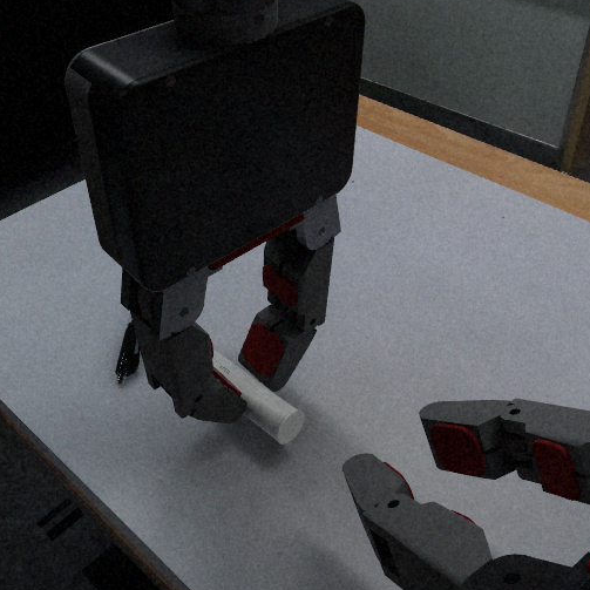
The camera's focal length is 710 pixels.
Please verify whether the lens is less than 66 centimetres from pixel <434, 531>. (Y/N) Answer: Y
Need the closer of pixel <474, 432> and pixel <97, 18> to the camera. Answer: pixel <474, 432>
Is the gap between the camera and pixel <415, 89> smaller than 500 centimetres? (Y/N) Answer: Y
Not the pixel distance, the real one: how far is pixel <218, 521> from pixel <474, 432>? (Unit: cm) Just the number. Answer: 17.9
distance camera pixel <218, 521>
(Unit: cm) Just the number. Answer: 46.3
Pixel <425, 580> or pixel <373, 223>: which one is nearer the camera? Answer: pixel <425, 580>
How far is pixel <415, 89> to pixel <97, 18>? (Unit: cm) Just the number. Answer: 88.1
